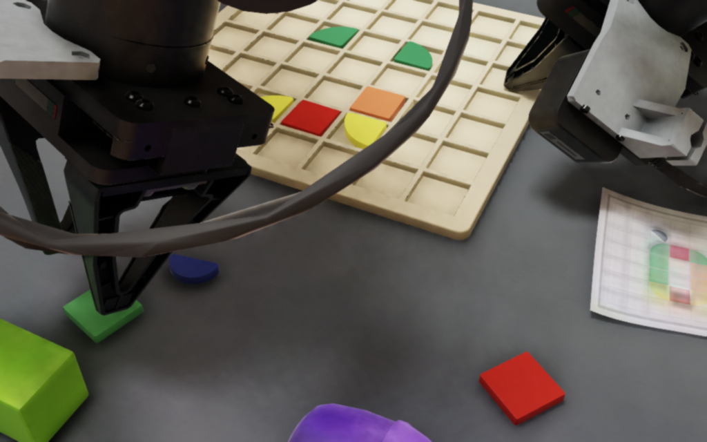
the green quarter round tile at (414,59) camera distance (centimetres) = 51.1
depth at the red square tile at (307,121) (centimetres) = 46.2
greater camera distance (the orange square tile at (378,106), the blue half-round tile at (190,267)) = orange square tile
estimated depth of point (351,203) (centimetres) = 41.9
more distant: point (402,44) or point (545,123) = point (402,44)
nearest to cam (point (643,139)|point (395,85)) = point (643,139)
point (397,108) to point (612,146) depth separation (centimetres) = 8.8
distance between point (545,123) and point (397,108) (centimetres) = 11.4
